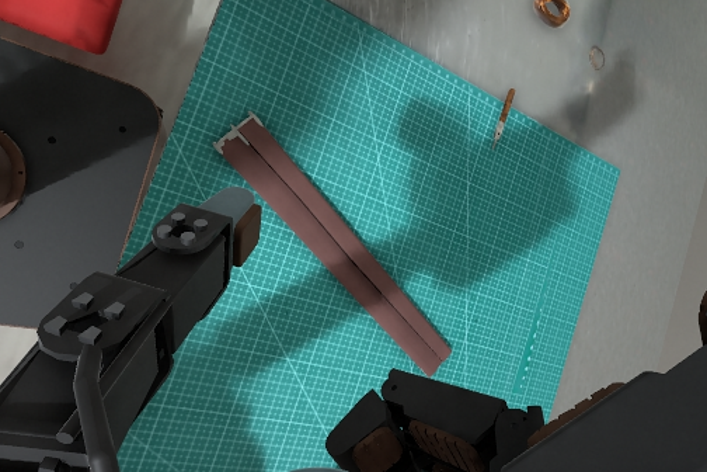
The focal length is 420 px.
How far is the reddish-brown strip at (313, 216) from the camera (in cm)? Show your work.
Real size ≈ 27.6 cm
Edges: (232, 129), (445, 358)
Apparent size = √((445 − 232)² + (358 − 129)²) = 313 px
Depth = focal length × real size / apparent size = 420 × 27.6 / 313 = 37.0 cm
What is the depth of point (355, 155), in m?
0.360
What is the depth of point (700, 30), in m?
0.547
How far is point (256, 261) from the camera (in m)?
0.331
